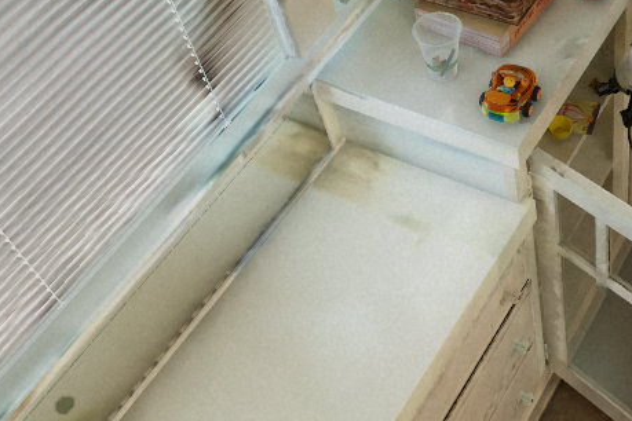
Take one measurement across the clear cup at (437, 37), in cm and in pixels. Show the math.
Real span ≈ 13.0 cm
Edges: (437, 12), (437, 81)
Span in pixels = 81 - 12 = 69 px
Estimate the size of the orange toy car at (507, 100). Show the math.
Real span ≈ 11.5 cm
Edges: (498, 120), (524, 66)
Span in pixels = √((524 - 498)² + (120 - 66)²) = 60 px
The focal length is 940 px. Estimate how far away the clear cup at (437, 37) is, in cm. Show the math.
Distance from the camera = focal length · real span / span in pixels = 940 · 13.0 / 69 = 177.1 cm
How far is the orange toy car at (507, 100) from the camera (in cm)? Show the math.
Distance from the camera = focal length · real span / span in pixels = 940 · 11.5 / 60 = 180.2 cm
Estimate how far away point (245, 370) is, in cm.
169.5
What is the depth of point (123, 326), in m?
1.61
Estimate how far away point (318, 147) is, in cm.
196.2
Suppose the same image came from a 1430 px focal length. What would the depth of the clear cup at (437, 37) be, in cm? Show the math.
Distance from the camera = focal length · real span / span in pixels = 1430 · 13.0 / 69 = 269.4 cm
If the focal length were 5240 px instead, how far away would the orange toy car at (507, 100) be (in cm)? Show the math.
Distance from the camera = focal length · real span / span in pixels = 5240 · 11.5 / 60 = 1004.3 cm
